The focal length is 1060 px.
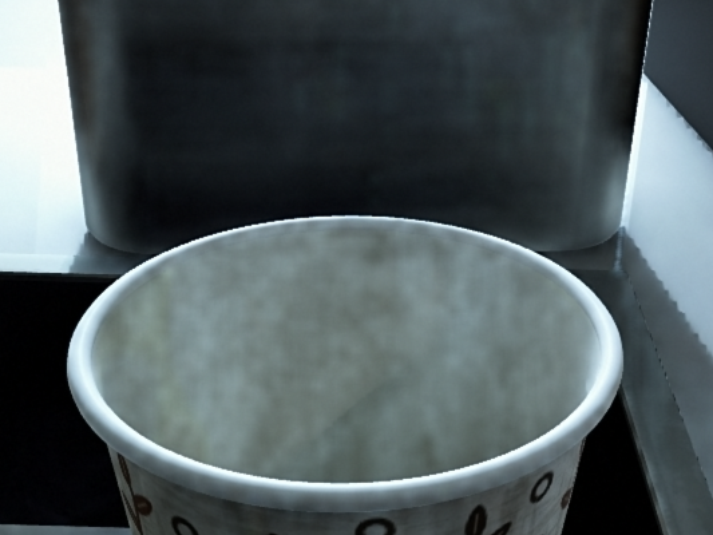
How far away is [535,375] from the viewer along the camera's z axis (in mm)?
199

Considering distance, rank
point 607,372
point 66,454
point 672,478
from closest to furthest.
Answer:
point 607,372 < point 672,478 < point 66,454

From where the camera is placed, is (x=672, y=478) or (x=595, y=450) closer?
(x=672, y=478)

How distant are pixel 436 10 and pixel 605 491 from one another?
7.52 inches

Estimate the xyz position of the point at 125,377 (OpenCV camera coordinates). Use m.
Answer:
(-0.040, 0.019, 0.185)

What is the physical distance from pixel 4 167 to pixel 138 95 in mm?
154

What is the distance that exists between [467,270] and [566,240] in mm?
257

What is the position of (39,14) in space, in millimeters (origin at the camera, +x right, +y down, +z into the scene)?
(-240, -192, 824)

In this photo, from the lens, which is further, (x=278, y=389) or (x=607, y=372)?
(x=278, y=389)

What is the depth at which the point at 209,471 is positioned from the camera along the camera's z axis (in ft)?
0.455

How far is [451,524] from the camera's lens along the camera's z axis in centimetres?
14.5

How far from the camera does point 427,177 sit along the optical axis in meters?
0.438

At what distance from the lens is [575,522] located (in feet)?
1.948

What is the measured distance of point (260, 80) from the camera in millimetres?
418

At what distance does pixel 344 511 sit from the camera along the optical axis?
0.135 m

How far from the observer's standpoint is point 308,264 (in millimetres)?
212

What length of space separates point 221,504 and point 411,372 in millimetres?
82
